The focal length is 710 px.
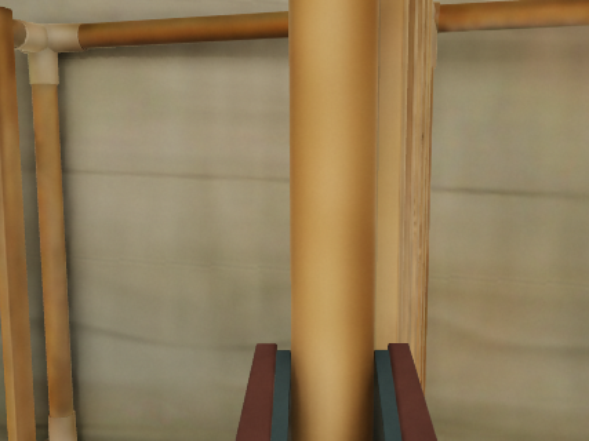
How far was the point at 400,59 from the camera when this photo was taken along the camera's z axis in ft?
0.604

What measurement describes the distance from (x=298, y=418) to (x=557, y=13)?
0.359 meters

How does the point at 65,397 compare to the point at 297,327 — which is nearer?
the point at 297,327

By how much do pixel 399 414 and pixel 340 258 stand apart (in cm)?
3.1

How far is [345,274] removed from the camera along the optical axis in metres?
0.136

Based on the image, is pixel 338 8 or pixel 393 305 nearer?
pixel 338 8

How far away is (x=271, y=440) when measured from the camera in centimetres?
12.5

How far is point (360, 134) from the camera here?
0.437ft

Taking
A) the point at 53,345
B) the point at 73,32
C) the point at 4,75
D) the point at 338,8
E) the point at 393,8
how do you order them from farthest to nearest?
the point at 53,345 → the point at 73,32 → the point at 4,75 → the point at 393,8 → the point at 338,8

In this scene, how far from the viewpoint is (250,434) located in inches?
4.94

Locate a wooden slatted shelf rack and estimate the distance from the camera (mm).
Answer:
(367, 309), 141 mm

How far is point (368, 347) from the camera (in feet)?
0.467

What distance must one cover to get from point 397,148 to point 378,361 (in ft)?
0.217

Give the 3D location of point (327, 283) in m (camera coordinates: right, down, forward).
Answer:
(0.006, 0.012, 0.137)

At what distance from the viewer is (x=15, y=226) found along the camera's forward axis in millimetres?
467

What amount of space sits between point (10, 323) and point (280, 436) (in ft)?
1.262

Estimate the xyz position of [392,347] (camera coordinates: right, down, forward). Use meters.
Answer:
(0.020, 0.026, 0.145)

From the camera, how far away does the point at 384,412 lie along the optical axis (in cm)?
13.1
